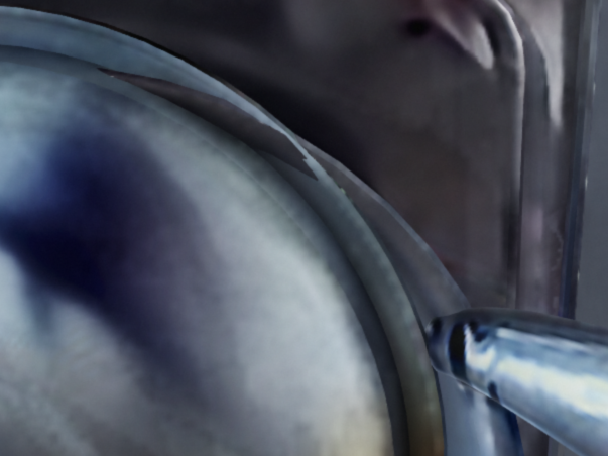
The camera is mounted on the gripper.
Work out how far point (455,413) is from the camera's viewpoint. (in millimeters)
321
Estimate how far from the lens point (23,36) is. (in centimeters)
30.1
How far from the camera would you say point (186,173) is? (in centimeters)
28.2
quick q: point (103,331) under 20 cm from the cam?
no
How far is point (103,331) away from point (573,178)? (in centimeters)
18.7
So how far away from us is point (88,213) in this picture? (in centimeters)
27.9
